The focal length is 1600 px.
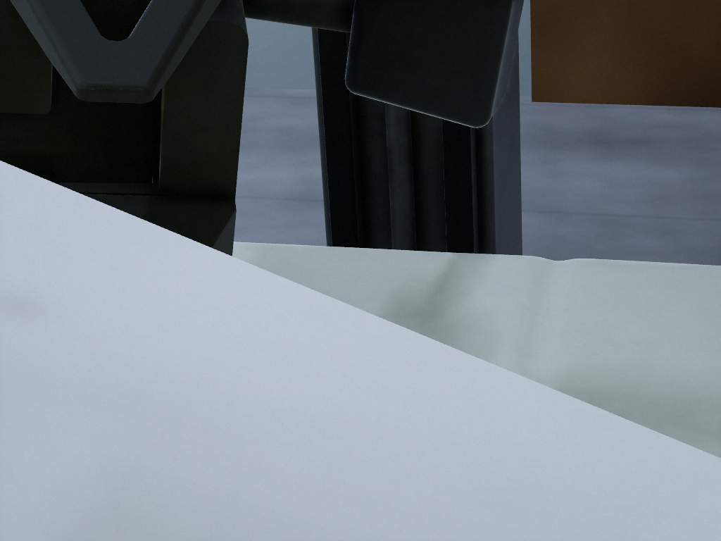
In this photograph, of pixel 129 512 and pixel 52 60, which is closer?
pixel 129 512

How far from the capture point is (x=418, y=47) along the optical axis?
1.391 feet

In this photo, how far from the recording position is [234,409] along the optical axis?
24.8 cm

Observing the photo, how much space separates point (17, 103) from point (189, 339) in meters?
0.158

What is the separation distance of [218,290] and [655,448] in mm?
80

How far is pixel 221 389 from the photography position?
0.251m

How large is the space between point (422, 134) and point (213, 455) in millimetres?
678

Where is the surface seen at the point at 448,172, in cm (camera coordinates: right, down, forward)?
(4.9, -5.5, 89.3)

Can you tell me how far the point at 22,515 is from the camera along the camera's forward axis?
0.696 feet

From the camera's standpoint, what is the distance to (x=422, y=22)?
16.52 inches

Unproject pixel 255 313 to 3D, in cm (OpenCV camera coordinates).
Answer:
(-1.8, 0.7, 27.5)

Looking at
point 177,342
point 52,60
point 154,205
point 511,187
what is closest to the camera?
point 177,342

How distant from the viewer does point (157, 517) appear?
0.722 feet

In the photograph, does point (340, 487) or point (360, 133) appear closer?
point (340, 487)

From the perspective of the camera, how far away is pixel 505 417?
0.269 meters

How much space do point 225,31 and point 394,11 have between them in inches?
1.99

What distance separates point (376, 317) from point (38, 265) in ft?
0.197

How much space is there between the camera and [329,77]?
0.888 metres

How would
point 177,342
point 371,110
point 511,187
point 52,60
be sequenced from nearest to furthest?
1. point 177,342
2. point 52,60
3. point 371,110
4. point 511,187

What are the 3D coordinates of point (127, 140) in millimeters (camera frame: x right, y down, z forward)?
(-63, -35, 434)

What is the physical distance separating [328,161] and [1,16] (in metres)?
0.529

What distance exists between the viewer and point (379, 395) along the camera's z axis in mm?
263

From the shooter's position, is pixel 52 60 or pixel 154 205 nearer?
pixel 52 60
